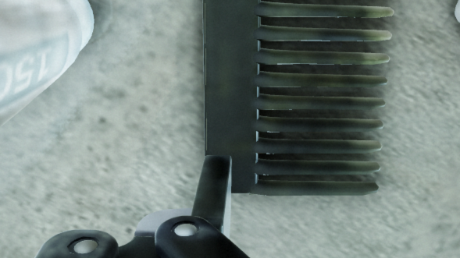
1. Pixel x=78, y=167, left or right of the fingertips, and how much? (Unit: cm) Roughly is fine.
From here, 10cm left.
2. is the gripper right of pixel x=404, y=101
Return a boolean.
false
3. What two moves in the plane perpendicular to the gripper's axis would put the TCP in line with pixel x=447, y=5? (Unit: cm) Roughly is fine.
The gripper should go 3cm right and 4cm up.
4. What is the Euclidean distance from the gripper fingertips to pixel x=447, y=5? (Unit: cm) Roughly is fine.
7cm from the fingertips.
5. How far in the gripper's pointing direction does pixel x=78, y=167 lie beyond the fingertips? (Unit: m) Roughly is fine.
About 0.04m along the axis.
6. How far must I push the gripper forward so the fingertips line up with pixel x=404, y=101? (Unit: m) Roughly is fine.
That'd be 0.04m.
